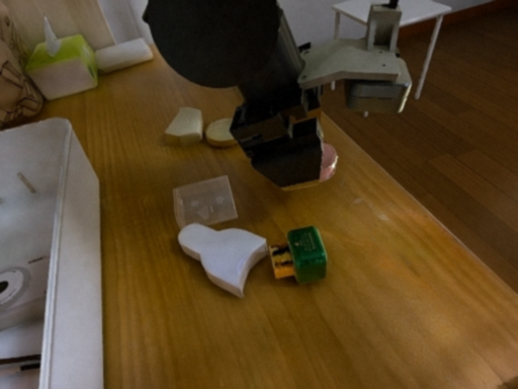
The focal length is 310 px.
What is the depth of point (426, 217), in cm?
31.7
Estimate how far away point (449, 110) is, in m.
1.662
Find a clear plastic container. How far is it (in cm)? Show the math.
Location: (198, 210)
Edges: (175, 210), (232, 196)
Size in the image = sqrt((232 - 175)^2 + (210 - 196)^2) = 59 px
Real size: about 6.0 cm
Distance = focal length * real size / size in the image = 310 * 6.0 / 59 = 31.5 cm
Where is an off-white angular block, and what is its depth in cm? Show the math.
Location: (182, 128)
Edges: (167, 127), (202, 127)
Size in the image = 202 - 167 = 35 px
Real size: about 4.7 cm
Distance = focal length * real size / size in the image = 310 * 4.7 / 35 = 41.6 cm
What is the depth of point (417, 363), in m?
0.230
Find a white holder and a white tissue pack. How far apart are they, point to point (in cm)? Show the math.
White holder: at (234, 255), depth: about 28.6 cm
White tissue pack: at (120, 60), depth: about 64.3 cm
Difference across the image: about 42.4 cm
Depth difference = 64.3 - 28.6 = 35.7 cm
Straight-line distance = sqrt(difference across the image^2 + depth difference^2) = sqrt(42.4^2 + 35.7^2) = 55.4 cm
